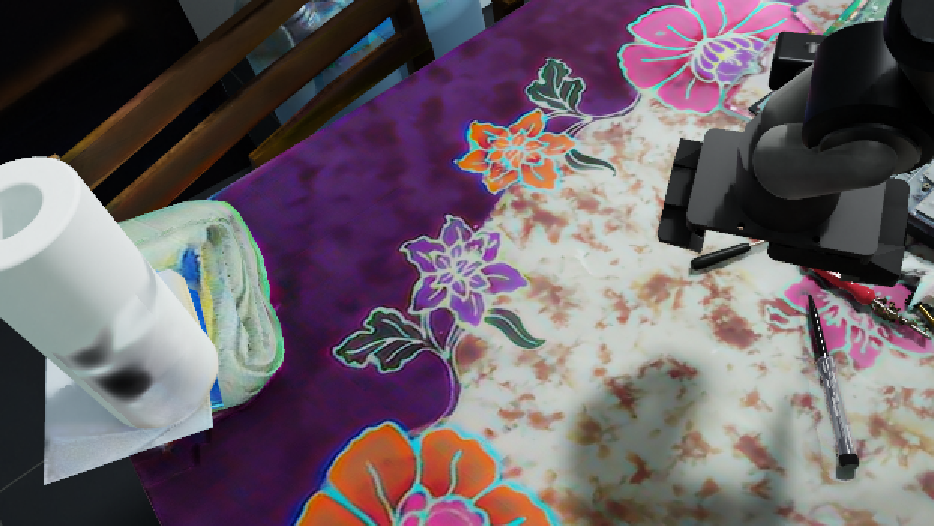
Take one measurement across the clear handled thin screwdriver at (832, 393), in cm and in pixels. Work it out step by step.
True size ≈ 13.3 cm
Opposite edges: (809, 294), (851, 470)
Size in pixels = √((851 - 809)² + (470 - 294)²) = 181 px
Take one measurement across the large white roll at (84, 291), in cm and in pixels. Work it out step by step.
True size ≈ 8.5 cm
Opposite edges: (36, 347), (129, 240)
Size in pixels = √((129 - 36)² + (347 - 240)²) = 142 px
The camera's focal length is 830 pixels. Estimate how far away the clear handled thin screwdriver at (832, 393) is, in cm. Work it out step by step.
Distance from the camera = focal length · true size / size in pixels = 830 · 13.3 / 181 = 61.0 cm
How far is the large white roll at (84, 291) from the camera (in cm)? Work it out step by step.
Distance from the camera = focal length · true size / size in pixels = 830 · 8.5 / 142 = 49.7 cm
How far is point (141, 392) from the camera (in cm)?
56.8
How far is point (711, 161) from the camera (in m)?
0.491
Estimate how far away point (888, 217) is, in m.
0.476
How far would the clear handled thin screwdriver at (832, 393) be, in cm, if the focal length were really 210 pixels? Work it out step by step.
Distance from the camera = focal length · true size / size in pixels = 210 · 13.3 / 181 = 15.4 cm
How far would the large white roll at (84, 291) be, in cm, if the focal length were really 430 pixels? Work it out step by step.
Distance from the camera = focal length · true size / size in pixels = 430 · 8.5 / 142 = 25.7 cm
